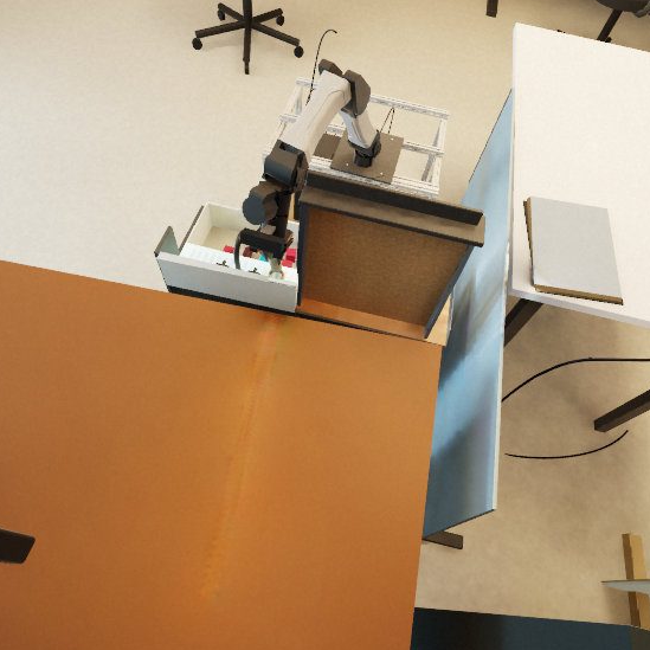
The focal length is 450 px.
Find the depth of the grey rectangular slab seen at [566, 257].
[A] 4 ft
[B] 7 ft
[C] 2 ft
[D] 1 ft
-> A
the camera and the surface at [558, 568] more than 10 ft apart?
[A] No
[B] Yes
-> A
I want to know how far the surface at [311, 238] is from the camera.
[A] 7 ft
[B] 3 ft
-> B
